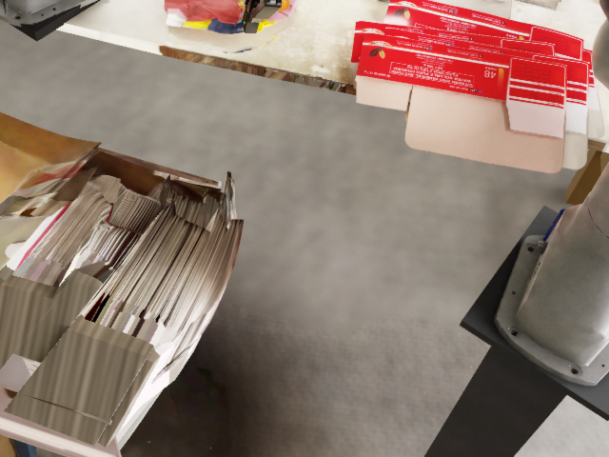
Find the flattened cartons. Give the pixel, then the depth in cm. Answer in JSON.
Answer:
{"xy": [528, 48], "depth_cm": 124.0}

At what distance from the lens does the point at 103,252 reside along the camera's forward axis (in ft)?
3.688

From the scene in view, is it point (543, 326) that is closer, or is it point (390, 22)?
point (543, 326)

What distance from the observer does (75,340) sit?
1093 mm

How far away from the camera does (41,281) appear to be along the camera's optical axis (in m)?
1.107

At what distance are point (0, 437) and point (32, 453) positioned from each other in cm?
12.4

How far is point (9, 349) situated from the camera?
111.7cm

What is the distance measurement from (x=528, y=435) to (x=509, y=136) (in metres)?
0.438

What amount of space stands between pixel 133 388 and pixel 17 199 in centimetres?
36.1

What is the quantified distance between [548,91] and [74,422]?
859 millimetres

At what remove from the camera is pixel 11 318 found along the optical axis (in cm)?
110.6

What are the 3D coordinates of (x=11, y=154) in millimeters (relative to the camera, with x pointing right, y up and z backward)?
(-524, 132, -1380)

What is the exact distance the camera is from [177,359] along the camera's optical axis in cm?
118.4

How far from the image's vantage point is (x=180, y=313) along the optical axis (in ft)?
3.772

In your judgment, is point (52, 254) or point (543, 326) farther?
point (52, 254)

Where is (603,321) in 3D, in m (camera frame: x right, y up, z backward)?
(0.339, -0.105, -0.882)

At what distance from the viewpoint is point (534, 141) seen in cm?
114.1

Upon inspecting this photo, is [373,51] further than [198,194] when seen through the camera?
No
